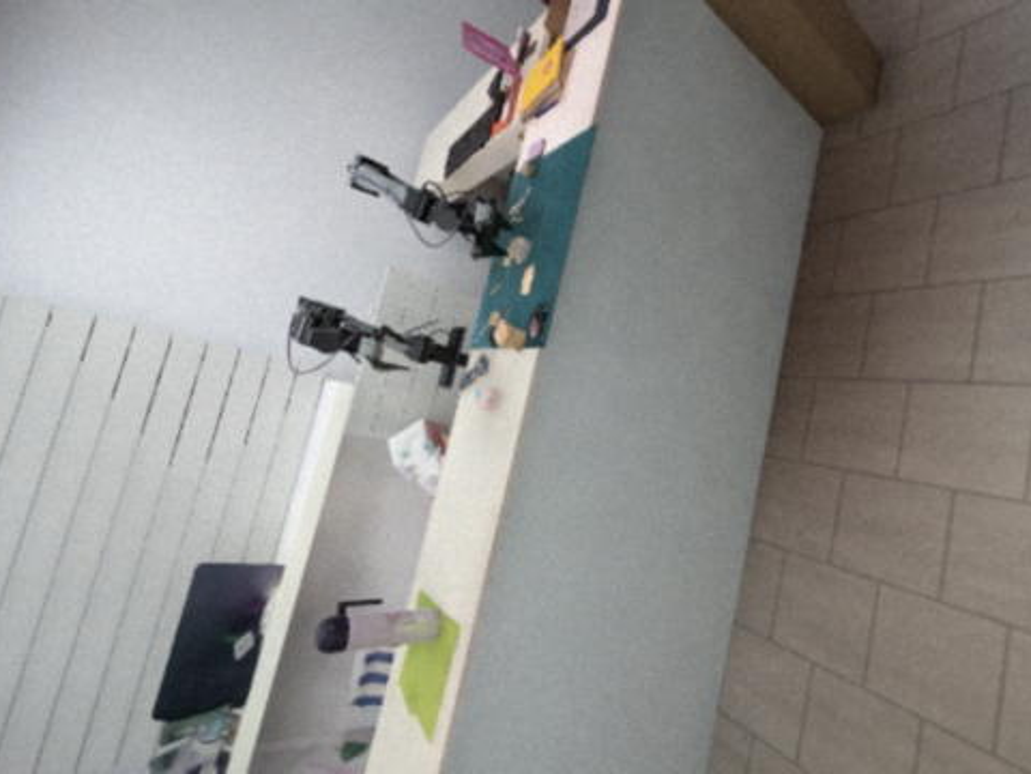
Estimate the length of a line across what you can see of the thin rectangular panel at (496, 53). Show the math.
Real size ≈ 21.9 cm
Edge pixels: (462, 33), (519, 67)
Size in pixels = √((519 - 462)² + (67 - 33)²) = 66 px
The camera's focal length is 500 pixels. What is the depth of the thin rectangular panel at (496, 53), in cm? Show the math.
Depth = focal length · real size / size in pixels = 500 · 21.9 / 66 = 165.9 cm
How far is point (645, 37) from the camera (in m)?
1.43
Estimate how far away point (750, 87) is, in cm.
172.5
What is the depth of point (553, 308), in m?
1.24
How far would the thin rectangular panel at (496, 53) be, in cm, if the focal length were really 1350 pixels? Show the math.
Depth = focal length · real size / size in pixels = 1350 · 21.9 / 66 = 448.0 cm
